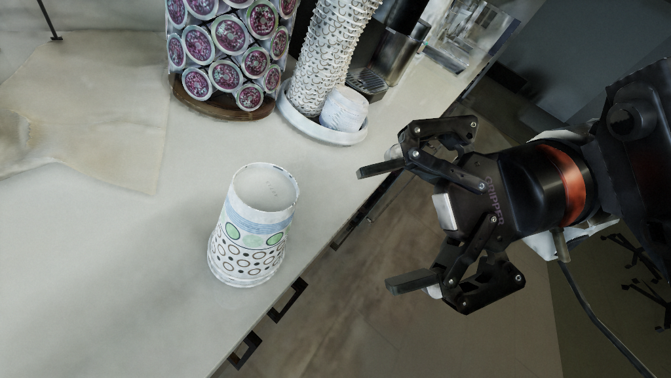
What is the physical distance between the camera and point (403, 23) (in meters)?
0.58

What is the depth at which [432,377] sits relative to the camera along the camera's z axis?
1.17m

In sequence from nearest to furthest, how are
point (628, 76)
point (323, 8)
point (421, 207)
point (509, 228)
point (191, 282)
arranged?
point (628, 76), point (509, 228), point (191, 282), point (323, 8), point (421, 207)

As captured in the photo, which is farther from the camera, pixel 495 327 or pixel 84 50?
pixel 495 327

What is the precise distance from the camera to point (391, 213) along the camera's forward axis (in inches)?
71.30

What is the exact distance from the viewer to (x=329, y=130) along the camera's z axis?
0.51 m

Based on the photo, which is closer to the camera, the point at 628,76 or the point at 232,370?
the point at 628,76

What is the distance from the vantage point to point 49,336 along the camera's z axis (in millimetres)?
204

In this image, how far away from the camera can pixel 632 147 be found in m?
0.15

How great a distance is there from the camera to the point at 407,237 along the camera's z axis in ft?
5.61

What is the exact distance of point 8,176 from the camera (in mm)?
254

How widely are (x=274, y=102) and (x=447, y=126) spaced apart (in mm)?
420

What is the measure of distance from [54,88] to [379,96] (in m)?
0.69

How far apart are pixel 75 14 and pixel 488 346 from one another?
202.2 centimetres

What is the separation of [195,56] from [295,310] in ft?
3.47

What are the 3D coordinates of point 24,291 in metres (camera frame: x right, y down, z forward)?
(-0.269, 0.089, 0.216)

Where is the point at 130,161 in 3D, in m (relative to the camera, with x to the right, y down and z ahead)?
(-0.267, -0.035, 0.324)
